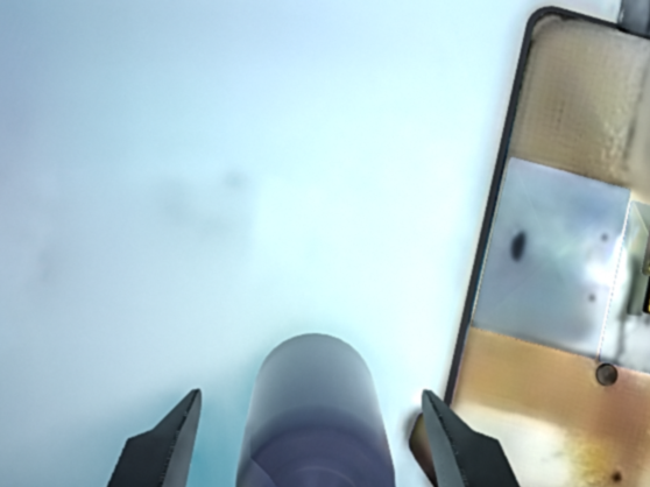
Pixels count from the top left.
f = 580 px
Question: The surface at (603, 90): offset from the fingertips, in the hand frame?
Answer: In gripper coordinates, the offset from the fingertips to the surface at (603, 90) is 11.5 cm to the right, 8.6 cm up and 7.9 cm forward.

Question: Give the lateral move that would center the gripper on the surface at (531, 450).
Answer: I need to move sideways to line up with the surface at (531, 450), and the move is 8.1 cm to the right.

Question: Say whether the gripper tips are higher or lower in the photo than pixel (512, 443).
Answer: In the photo, the gripper tips appear higher than pixel (512, 443).

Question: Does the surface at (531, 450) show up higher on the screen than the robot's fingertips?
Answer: No.

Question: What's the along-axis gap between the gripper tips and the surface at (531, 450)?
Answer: Along the gripper's pointing direction, the surface at (531, 450) lies ahead of the fingertips by 1.1 cm.

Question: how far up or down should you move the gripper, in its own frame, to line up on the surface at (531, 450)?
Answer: From the hand camera's perspective, the surface at (531, 450) is offset from the gripper centerline by 3.4 cm down.

